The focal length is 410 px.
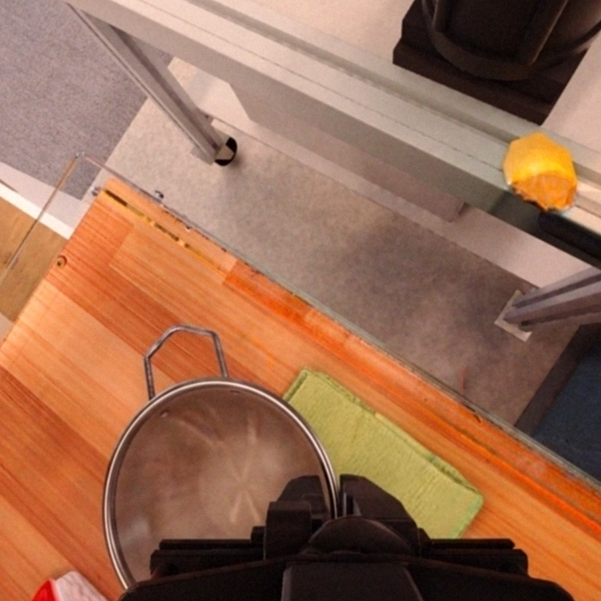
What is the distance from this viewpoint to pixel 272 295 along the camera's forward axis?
227 millimetres

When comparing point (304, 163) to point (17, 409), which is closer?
point (17, 409)

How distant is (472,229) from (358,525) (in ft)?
1.742

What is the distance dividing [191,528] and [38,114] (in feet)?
3.628

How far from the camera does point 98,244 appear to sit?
0.827 ft

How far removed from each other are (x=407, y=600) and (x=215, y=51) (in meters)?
0.297

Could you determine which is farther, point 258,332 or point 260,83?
point 260,83

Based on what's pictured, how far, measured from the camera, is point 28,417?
0.249 m

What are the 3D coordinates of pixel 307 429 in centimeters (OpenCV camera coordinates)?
(0.2, 4.7, 15.0)

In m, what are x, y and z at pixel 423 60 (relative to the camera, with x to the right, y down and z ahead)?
(0.067, -0.131, 0.223)

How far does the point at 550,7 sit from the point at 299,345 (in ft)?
0.588

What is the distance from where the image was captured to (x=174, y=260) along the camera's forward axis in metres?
0.241

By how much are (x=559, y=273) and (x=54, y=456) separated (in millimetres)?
577

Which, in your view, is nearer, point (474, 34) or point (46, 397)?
point (474, 34)

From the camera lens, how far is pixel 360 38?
0.942 feet

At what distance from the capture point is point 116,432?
0.774ft

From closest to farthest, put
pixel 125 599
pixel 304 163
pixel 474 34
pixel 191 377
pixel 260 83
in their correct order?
pixel 125 599 < pixel 474 34 < pixel 191 377 < pixel 260 83 < pixel 304 163

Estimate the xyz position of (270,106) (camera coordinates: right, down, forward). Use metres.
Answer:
(-0.040, -0.260, 0.548)

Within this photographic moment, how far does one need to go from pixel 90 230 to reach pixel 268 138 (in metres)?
0.442

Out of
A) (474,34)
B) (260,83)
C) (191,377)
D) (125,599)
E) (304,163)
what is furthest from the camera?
(304,163)

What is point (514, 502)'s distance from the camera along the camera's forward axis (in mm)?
192

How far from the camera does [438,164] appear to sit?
234 millimetres

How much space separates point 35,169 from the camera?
3.110 feet
